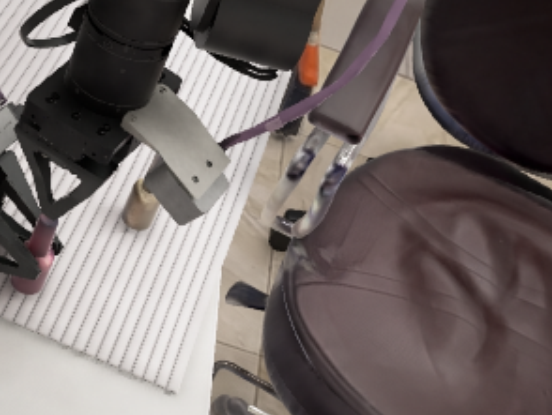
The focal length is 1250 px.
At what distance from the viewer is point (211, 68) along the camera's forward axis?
1.208 meters

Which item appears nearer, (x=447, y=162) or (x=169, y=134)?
(x=169, y=134)

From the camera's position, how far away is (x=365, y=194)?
1343mm

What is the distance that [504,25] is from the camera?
1.341 metres

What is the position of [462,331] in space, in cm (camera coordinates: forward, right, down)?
(123.8, 18.2, 12.1)

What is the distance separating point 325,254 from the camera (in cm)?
123.7

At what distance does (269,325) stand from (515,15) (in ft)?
1.379

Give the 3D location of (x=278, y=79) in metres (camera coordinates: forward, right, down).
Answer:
(1.239, 0.002, -0.125)

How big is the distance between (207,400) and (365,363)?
0.274 metres

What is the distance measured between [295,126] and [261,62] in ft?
5.500

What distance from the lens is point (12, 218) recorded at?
940 mm

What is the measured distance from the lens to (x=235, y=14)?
0.737m

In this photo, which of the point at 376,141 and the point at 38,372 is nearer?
the point at 38,372

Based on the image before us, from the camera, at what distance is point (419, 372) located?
1191 mm

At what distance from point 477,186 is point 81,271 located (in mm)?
590

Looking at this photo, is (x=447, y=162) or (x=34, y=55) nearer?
(x=34, y=55)

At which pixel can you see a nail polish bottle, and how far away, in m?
(143, 213), 0.998 m

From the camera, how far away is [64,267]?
954mm
